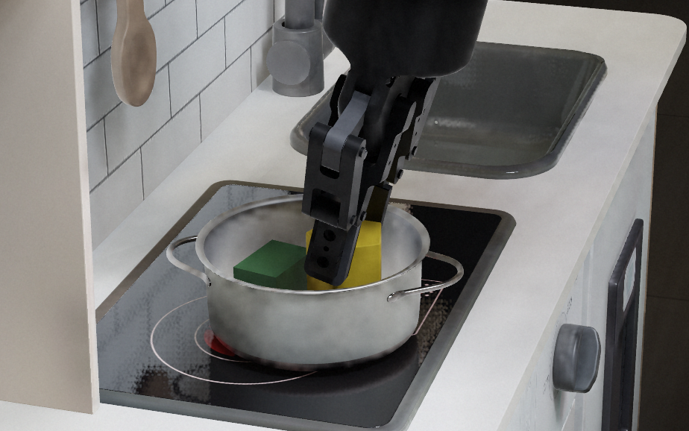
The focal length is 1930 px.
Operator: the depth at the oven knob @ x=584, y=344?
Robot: around 113.3 centimetres
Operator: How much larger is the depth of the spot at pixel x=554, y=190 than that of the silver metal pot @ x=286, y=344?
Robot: around 23.3 centimetres
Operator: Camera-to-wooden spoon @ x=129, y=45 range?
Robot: around 107.0 centimetres
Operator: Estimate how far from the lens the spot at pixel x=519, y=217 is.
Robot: around 116.6 centimetres
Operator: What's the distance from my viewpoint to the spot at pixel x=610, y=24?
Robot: around 149.7 centimetres
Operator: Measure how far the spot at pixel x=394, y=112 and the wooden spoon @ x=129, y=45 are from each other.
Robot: around 20.4 centimetres
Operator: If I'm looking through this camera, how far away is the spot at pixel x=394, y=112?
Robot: around 93.2 centimetres
